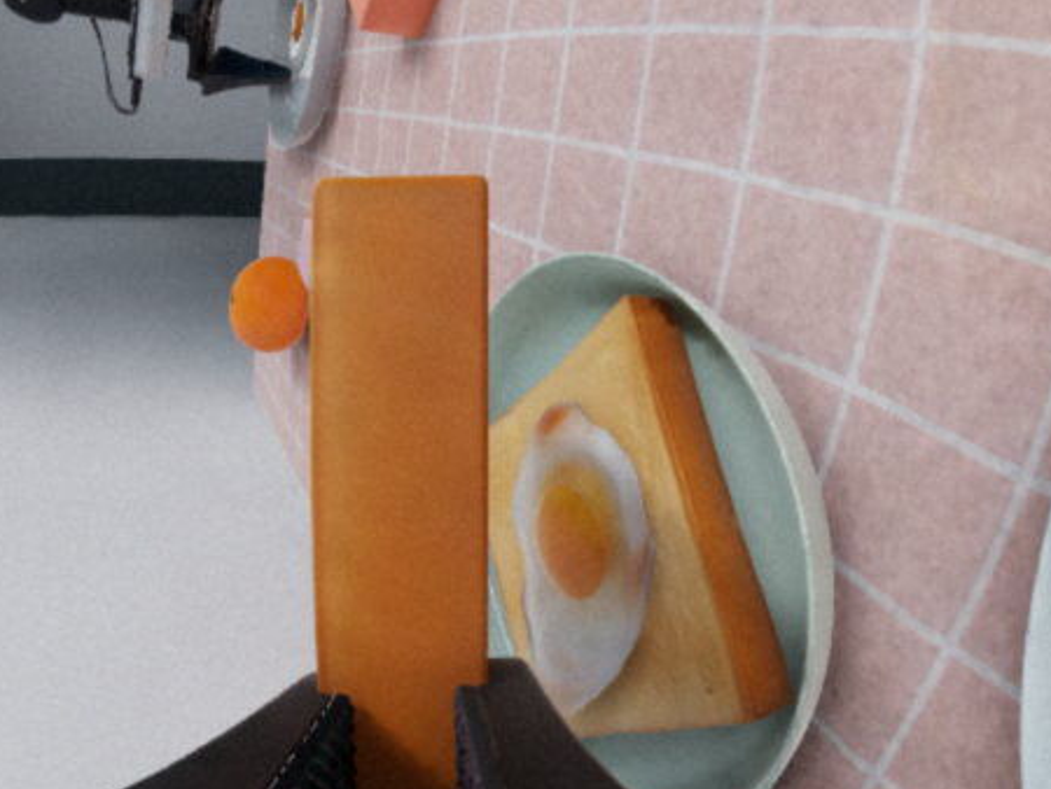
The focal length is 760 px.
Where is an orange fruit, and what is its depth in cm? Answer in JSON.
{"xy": [262, 325], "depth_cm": 54.1}
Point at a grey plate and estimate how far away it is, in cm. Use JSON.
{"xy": [309, 103], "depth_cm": 49.4}
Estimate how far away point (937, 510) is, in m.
0.13
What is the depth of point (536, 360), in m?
0.27
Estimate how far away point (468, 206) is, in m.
0.07
